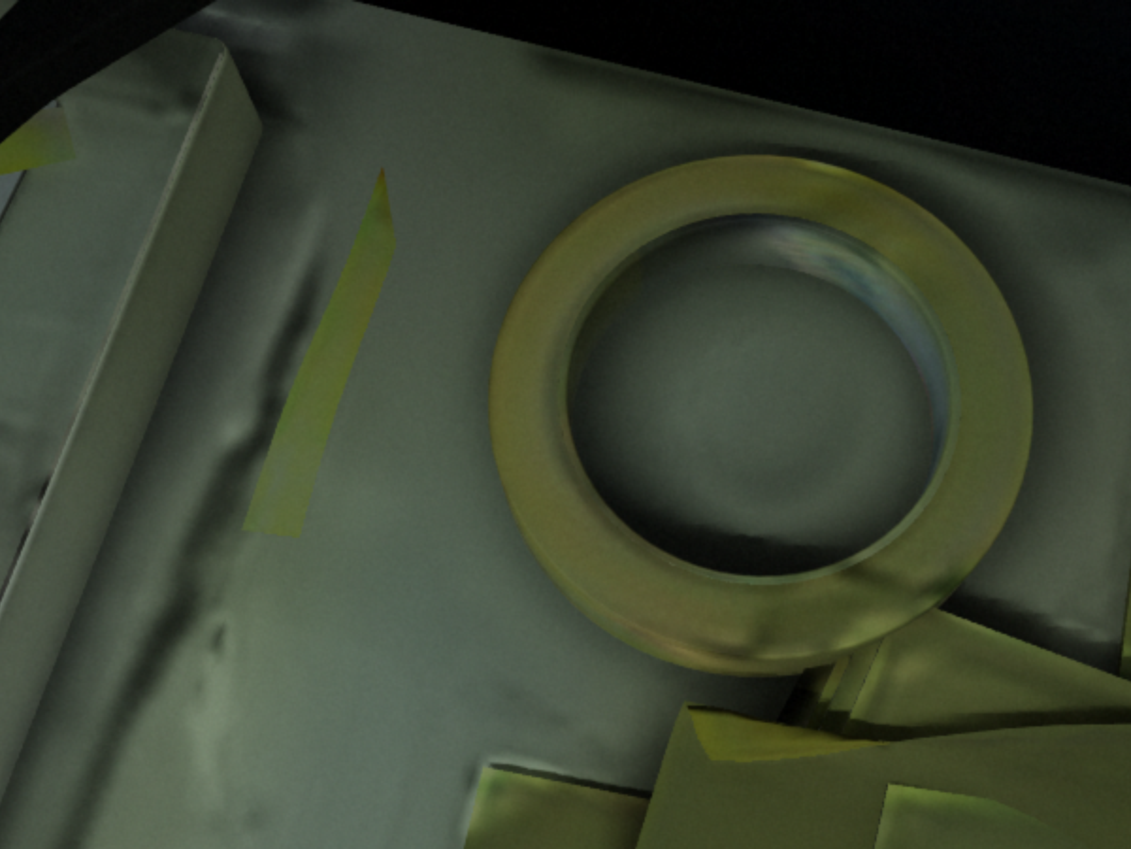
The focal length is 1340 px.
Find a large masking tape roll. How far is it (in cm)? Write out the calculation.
Pixel: (794, 197)
Opposite edges: (520, 534), (996, 286)
Span in pixels = sqrt((996 - 520)^2 + (534 - 286)^2) = 537 px
Actual span: about 10.8 cm
Distance from the camera = focal length * actual span / span in pixels = 1340 * 10.8 / 537 = 26.9 cm
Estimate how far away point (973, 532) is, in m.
0.26
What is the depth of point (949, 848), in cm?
23.8
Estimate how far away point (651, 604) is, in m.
0.25
